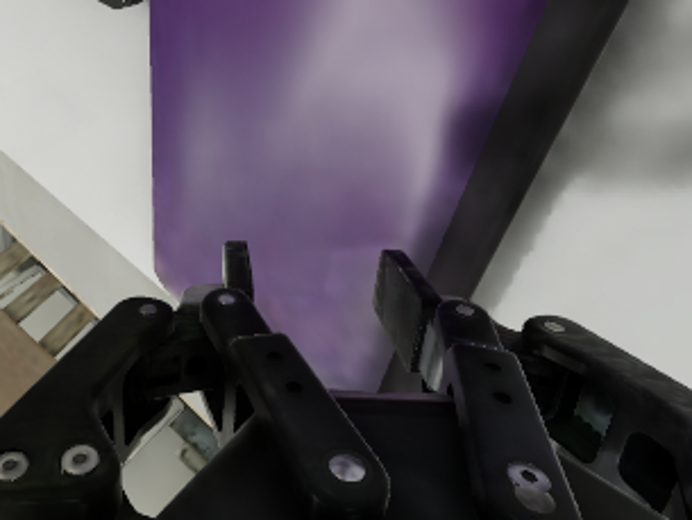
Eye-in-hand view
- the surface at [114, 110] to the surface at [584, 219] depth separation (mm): 88
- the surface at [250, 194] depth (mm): 255
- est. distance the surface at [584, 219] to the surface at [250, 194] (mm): 138
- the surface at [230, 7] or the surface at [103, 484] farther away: surface at [230, 7]
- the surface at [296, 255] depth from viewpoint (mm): 261
